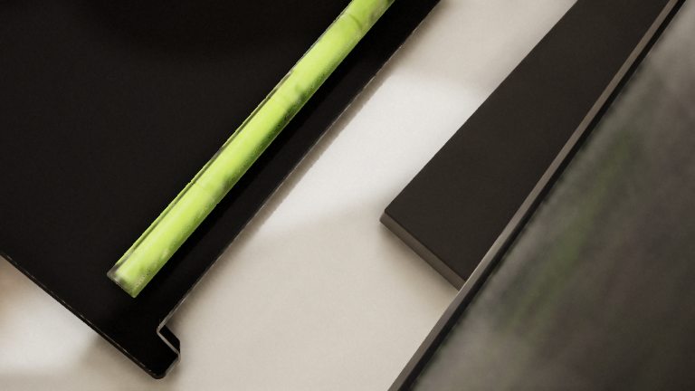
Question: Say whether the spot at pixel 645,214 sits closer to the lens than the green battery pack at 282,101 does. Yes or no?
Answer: yes

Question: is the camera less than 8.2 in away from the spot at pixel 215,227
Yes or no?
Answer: no

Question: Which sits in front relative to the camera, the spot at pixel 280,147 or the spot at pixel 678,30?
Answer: the spot at pixel 678,30

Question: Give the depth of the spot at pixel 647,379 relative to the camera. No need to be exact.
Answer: 5 in

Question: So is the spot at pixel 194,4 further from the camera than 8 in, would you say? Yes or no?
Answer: yes

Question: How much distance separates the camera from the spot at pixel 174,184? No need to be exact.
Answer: 16 in

